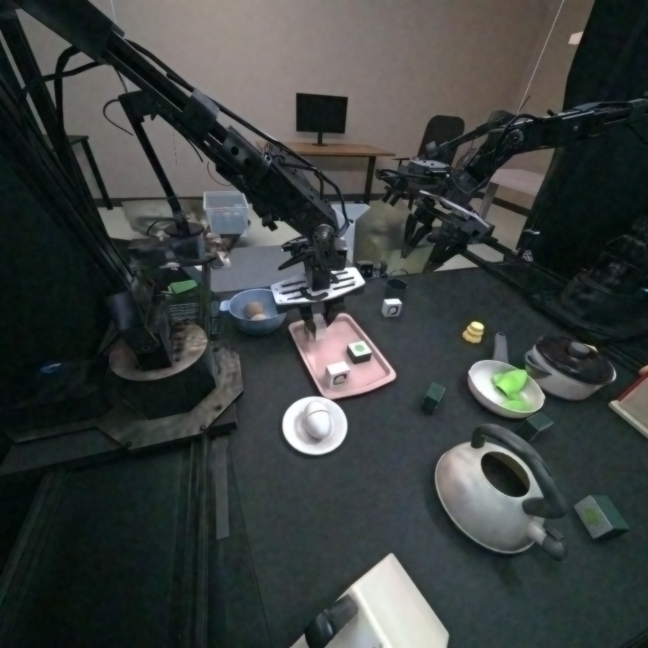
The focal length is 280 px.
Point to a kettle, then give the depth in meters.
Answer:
[493,504], 0.313 meters

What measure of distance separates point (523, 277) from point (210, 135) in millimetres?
974

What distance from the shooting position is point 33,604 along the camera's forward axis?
276 mm

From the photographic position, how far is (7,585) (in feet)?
0.902

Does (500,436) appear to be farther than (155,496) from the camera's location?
No

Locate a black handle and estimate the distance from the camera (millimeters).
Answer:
(336, 618), 162 millimeters

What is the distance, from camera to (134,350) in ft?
1.091

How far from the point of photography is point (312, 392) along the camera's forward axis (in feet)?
1.622

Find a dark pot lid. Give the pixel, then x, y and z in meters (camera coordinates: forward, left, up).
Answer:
(562, 354), at (0.505, -0.423, -0.054)

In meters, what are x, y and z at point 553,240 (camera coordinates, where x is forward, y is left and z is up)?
(0.890, -0.718, 0.262)

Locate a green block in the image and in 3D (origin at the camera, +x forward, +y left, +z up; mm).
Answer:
[598,524], at (340, -328, -240)

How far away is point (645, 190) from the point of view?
696mm

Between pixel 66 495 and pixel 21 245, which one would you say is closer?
pixel 66 495

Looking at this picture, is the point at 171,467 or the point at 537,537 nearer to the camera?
the point at 537,537

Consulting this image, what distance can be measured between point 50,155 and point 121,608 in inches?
17.11

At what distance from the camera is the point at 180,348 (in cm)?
39.8

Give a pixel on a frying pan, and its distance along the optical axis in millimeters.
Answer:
(478, 384), 530 millimeters

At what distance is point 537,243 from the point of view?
949 millimetres

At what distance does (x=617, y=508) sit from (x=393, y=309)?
464 mm

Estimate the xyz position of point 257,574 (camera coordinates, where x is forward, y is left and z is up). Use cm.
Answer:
(30.2, 7.0, -26.6)

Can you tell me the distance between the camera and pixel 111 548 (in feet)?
1.025

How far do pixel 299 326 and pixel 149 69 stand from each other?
45.7 cm
